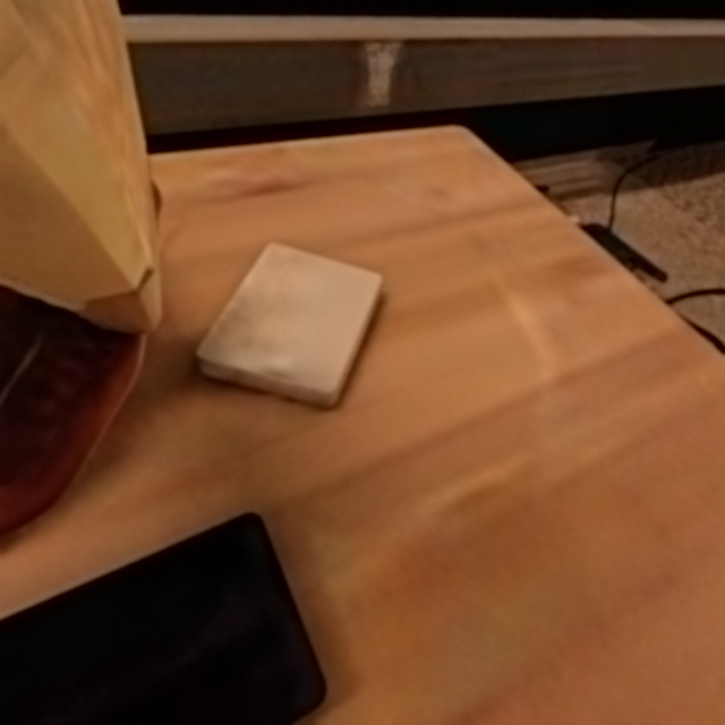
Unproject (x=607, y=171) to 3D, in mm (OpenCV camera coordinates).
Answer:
(853, -664, 1398)

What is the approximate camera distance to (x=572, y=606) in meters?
0.170

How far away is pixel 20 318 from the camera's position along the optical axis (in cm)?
9.9

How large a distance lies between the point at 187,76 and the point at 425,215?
0.488 meters

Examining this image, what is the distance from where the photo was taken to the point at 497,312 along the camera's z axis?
268mm

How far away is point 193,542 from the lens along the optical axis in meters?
0.143

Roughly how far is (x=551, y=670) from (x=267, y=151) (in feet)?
1.286

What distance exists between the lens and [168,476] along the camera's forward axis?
18.1 centimetres

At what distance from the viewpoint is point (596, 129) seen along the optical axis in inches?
51.45

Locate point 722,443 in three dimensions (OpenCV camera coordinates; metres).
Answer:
(0.204, 0.046, 0.228)

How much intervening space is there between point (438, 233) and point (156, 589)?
27.9cm

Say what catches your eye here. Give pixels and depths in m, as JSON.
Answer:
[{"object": "white rectangular block", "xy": [330, 303], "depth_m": 0.230}]

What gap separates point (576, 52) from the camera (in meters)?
0.819

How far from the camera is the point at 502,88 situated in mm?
812

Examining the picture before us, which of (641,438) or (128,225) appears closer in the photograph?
(128,225)

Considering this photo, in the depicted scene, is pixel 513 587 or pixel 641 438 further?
pixel 641 438

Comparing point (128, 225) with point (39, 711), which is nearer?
point (128, 225)

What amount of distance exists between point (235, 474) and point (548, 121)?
4.608ft
